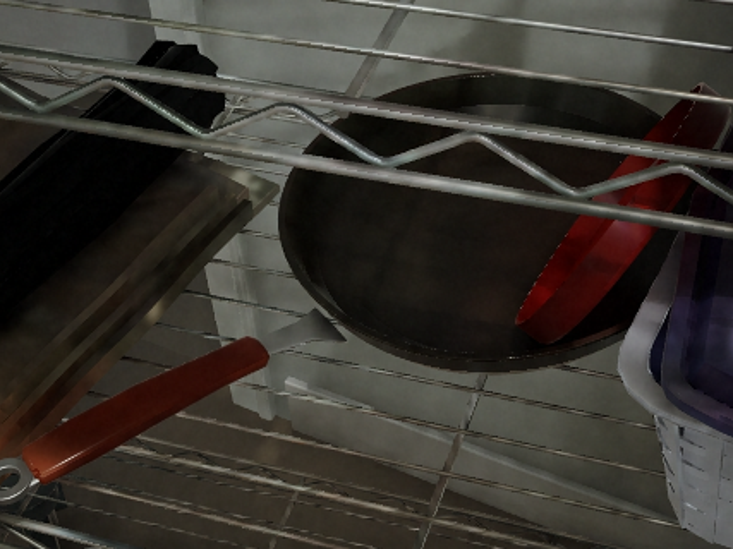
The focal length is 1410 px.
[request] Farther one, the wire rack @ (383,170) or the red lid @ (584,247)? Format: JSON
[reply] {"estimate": "red lid"}
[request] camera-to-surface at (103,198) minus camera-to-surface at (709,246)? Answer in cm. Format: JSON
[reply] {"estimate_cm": 18}
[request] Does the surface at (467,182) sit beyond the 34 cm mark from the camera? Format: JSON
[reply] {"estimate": true}
